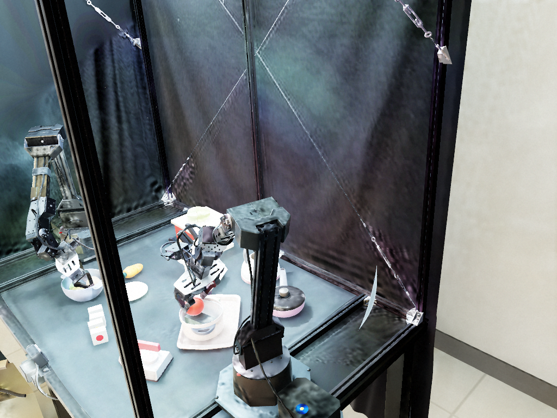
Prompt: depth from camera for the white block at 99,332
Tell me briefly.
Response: Close to 4.0 ft.

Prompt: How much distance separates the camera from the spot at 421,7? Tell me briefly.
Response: About 3.2 ft.

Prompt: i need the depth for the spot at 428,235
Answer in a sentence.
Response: It's 3.6 ft away.

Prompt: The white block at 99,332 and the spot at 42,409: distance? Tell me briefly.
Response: Roughly 3.6 ft.

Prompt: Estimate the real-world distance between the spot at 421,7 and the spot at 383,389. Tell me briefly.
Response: Roughly 3.6 ft.

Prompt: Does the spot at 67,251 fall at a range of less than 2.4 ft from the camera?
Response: no

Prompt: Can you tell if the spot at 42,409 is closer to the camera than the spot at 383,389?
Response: no

